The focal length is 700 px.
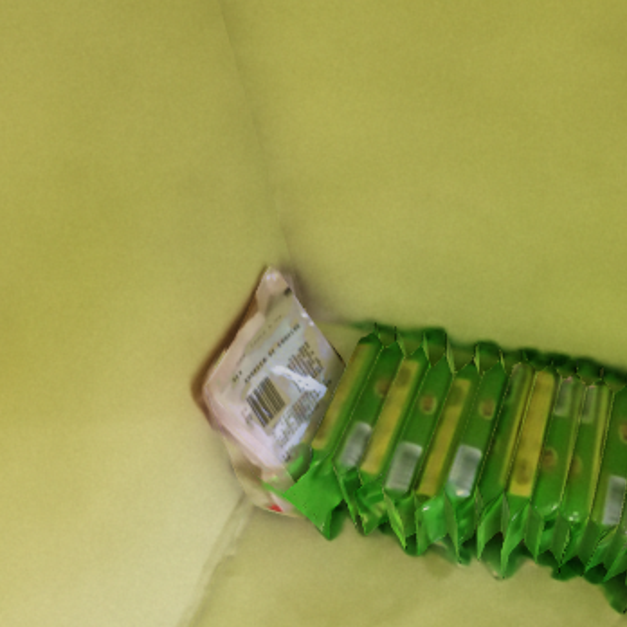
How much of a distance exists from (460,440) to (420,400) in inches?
1.24

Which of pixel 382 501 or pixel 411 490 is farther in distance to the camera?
pixel 382 501

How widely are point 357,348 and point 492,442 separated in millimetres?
96

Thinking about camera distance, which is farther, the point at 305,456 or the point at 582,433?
the point at 305,456

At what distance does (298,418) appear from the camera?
367 mm

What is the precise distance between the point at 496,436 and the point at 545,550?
6.8 cm

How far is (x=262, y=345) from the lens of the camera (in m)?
0.362

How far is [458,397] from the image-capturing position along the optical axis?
0.358 metres

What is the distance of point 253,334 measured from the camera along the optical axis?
1.175ft

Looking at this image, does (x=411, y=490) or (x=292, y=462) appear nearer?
(x=411, y=490)

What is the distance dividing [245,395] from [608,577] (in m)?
0.207

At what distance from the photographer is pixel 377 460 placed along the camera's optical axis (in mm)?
343

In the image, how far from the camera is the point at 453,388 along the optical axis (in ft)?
1.191

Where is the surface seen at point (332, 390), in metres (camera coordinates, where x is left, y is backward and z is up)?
(-0.010, -0.387, -0.042)

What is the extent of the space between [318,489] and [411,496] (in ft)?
0.174

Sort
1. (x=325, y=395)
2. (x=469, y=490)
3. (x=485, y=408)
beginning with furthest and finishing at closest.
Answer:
(x=325, y=395) > (x=485, y=408) > (x=469, y=490)

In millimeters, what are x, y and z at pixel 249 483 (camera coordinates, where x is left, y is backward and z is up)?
(35, -374, -92)

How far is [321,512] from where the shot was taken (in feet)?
1.209

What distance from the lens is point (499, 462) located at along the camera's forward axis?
32.8cm

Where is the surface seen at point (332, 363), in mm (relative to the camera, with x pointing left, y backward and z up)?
(-10, -389, -27)

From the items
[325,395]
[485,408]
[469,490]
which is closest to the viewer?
[469,490]

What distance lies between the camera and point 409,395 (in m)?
0.365

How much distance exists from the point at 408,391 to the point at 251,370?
8.3cm
